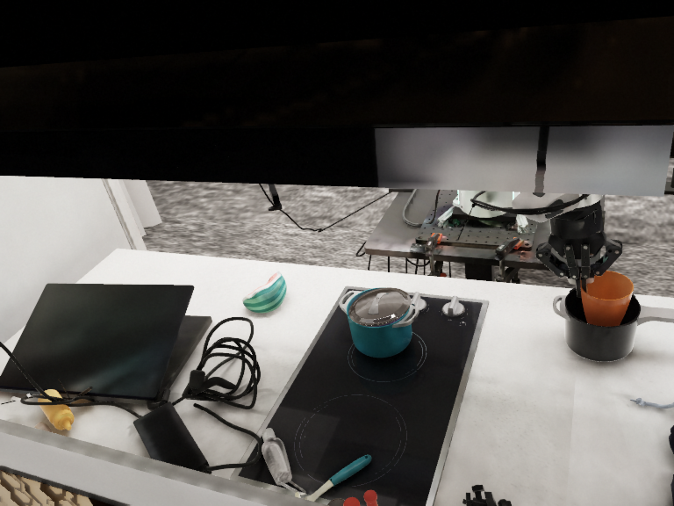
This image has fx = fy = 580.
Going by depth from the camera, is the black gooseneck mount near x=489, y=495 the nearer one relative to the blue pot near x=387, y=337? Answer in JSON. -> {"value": true}
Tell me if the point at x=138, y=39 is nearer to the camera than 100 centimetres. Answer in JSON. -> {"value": true}
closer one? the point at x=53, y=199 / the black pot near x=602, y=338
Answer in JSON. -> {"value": "black pot near x=602, y=338"}
